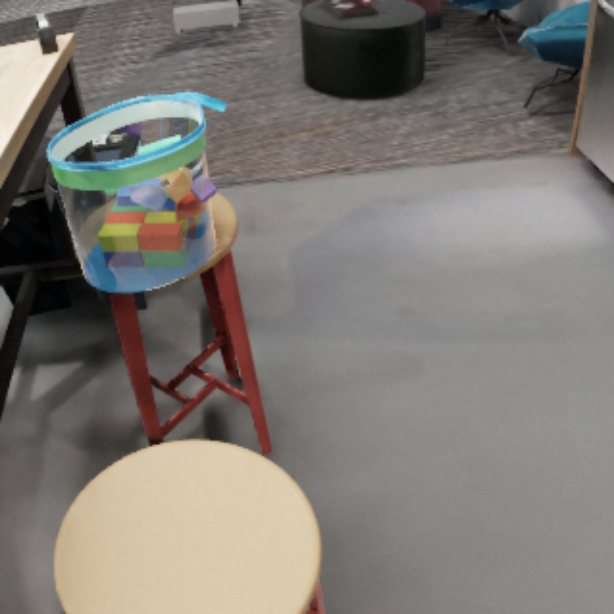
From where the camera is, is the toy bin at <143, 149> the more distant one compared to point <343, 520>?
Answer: no
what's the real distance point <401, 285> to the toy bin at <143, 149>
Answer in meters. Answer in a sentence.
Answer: Measured in 3D, the distance from point <401, 285> to the toy bin at <143, 149> is 1.19 m.
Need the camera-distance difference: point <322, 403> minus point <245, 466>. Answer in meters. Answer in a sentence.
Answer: The extra depth of point <322, 403> over point <245, 466> is 0.94 m.
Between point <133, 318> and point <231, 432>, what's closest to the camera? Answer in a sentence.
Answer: Depth-wise, of point <133, 318> and point <231, 432>, the nearer is point <133, 318>.
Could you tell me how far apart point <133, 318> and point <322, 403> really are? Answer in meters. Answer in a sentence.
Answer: The direct distance between point <133, 318> and point <322, 403> works out to 0.72 m.
